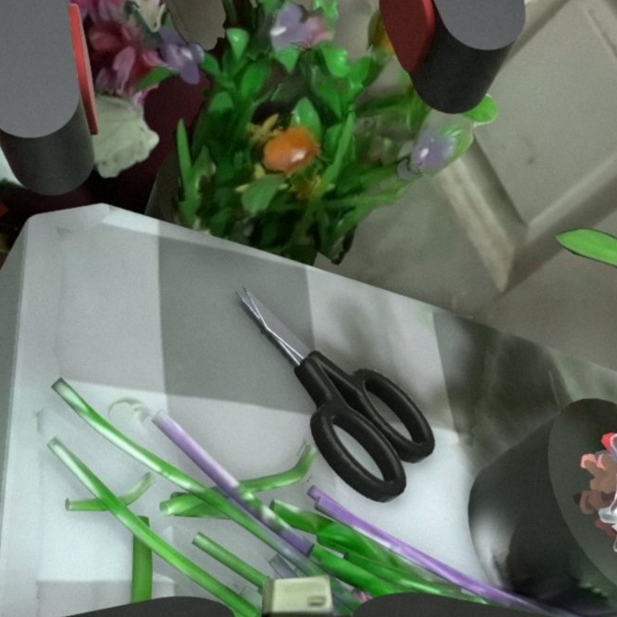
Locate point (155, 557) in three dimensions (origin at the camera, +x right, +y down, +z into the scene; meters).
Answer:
(-0.058, 0.095, 0.361)

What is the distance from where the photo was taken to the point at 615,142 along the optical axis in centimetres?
63.0

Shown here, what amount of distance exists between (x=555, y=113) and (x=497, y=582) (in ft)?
1.148

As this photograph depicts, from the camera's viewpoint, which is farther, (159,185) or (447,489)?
(159,185)

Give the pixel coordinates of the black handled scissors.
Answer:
(343, 403)

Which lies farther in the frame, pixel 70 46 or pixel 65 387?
pixel 65 387

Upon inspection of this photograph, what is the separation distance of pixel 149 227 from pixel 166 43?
169mm

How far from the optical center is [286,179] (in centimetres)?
63.6

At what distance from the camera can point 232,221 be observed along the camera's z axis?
684 millimetres

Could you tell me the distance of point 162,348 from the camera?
414 millimetres

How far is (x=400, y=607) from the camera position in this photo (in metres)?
0.192

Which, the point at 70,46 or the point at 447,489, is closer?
the point at 70,46

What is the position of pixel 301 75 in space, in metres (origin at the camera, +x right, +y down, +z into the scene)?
(-0.005, -0.146, 0.615)

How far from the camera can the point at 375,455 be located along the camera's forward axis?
0.441 meters

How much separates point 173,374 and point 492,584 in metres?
0.178

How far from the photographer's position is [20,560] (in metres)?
0.334

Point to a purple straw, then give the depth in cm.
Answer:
(245, 500), 37.8 cm

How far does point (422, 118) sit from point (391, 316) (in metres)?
0.169

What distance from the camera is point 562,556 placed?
40.6 centimetres
